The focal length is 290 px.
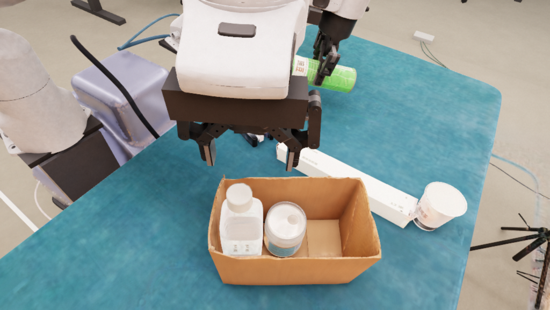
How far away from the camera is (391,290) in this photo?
50.9 cm

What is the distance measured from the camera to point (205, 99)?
0.180 metres

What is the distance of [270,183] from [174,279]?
0.237 meters

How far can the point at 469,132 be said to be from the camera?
78.4 centimetres

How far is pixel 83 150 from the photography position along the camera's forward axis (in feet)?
2.265

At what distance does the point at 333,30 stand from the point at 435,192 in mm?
391

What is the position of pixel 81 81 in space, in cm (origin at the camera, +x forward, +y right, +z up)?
(77.4, -51.8, 19.6)

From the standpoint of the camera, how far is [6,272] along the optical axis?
48.7 cm

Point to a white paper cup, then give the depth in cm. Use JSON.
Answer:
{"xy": [446, 198], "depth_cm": 57.5}

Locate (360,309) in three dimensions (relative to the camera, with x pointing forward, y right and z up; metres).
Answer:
(0.487, 0.144, -0.259)

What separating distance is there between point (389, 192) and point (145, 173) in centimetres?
51.9

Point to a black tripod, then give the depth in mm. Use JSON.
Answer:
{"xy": [545, 232], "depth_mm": 1091}

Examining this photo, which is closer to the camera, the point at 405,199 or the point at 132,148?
the point at 405,199

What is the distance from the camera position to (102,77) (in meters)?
0.786

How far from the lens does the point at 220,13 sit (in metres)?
0.170

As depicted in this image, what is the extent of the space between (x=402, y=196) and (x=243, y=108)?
501 millimetres

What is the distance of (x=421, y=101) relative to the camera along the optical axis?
85.7 cm

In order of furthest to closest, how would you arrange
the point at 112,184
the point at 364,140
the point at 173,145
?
the point at 364,140 → the point at 173,145 → the point at 112,184

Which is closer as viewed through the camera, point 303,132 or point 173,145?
point 303,132
